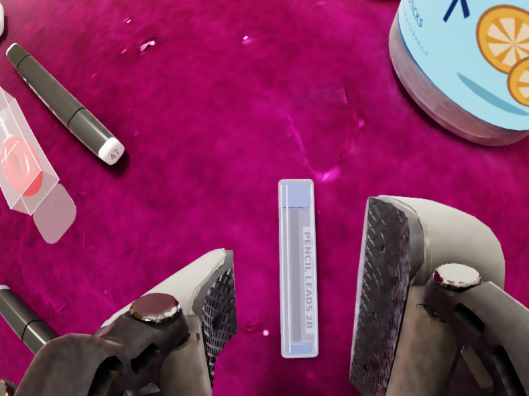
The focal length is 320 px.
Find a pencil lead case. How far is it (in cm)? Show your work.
Position in the image: (294, 289)
Opposite edges: (279, 282), (317, 281)
Size in pixels = √((317 − 279)² + (282 − 281)²) = 38 px
Physical size ≈ 1.5 cm
Distance from the camera = focal length × physical size / size in pixels = 320 × 1.5 / 38 = 12.6 cm
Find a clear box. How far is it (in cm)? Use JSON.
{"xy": [20, 150], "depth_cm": 13.2}
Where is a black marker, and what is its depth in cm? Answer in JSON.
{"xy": [60, 102], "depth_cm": 14.2}
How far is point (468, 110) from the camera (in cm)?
12.6
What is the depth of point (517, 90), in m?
0.099
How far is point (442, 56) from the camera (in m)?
0.115
